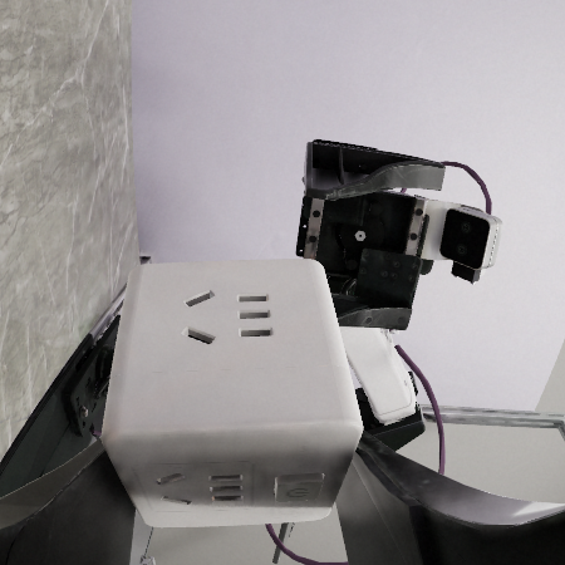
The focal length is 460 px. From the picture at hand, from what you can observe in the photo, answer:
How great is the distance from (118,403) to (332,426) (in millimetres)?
47

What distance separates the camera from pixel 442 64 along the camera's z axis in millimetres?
680

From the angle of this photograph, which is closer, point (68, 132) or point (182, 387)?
point (182, 387)

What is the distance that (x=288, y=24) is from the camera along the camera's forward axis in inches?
26.31

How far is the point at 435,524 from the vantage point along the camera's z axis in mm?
65

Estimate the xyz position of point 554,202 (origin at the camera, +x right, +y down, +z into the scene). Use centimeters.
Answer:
(50.4, -16.6, 76.0)

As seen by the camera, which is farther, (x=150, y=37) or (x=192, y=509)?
(x=150, y=37)

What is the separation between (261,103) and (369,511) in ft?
2.370

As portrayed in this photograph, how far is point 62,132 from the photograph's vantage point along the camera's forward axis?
0.462 metres

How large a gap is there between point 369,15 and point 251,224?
0.413 metres

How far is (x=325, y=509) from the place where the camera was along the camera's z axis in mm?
126

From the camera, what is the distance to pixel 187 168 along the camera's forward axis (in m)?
0.777

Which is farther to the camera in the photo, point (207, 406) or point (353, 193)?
point (353, 193)

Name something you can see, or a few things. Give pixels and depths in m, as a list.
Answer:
- white cube plug [279,412]: 0.096 m

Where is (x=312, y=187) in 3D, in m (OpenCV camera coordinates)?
(0.017, -0.056, 0.267)

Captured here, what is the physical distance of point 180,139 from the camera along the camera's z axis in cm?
75.6

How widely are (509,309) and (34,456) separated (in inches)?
33.54

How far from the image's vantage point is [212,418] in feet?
0.307
